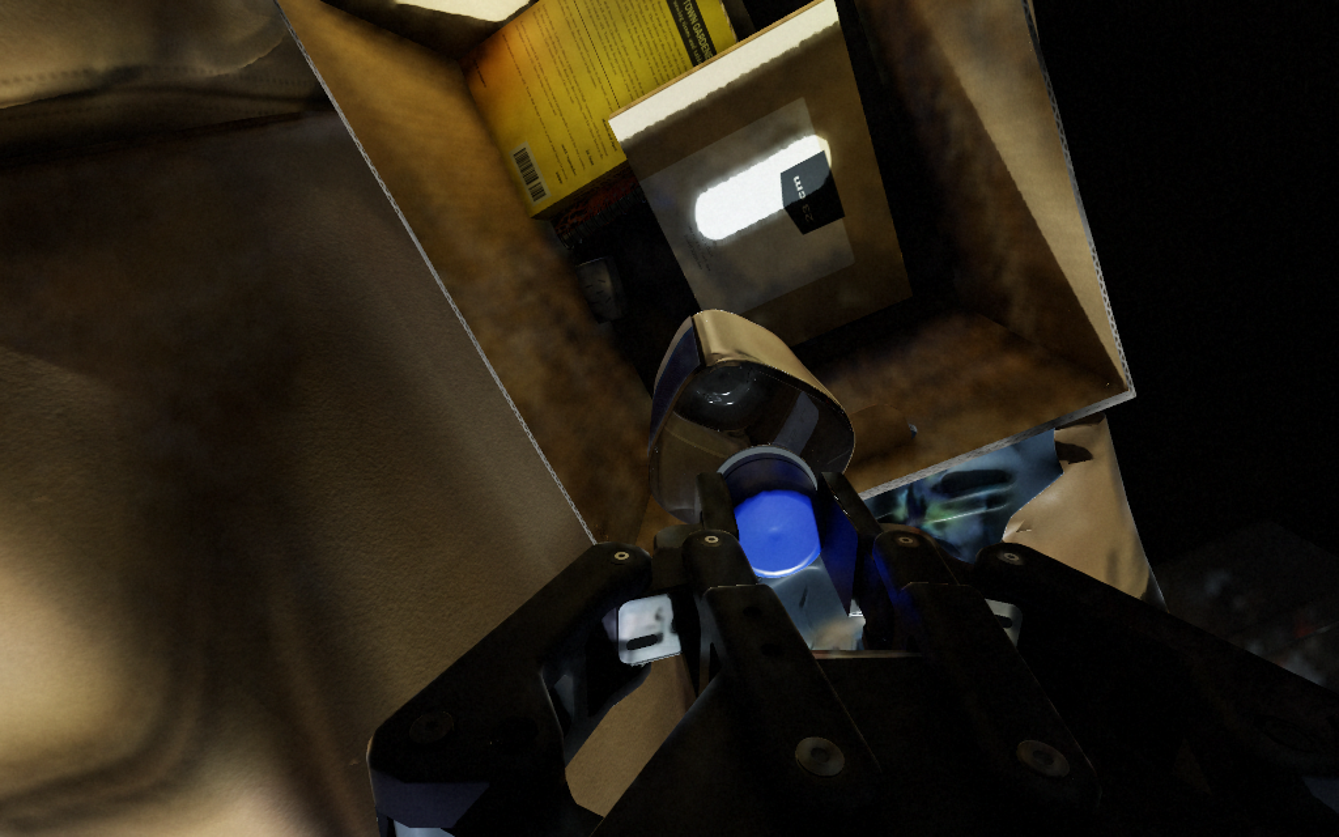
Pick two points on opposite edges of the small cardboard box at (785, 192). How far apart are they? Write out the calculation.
True span ≈ 22.4 cm
Opposite edges: (717, 55), (849, 321)
Apparent span = √((849 − 717)² + (321 − 55)²) = 297 px
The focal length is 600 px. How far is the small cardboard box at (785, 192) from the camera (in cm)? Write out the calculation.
Depth = focal length × true span / apparent span = 600 × 22.4 / 297 = 45.3 cm
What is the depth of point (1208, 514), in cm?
134.0
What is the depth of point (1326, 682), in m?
1.065
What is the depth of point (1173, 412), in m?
1.230
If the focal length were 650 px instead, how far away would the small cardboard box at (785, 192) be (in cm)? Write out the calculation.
Depth = focal length × true span / apparent span = 650 × 22.4 / 297 = 49.0 cm
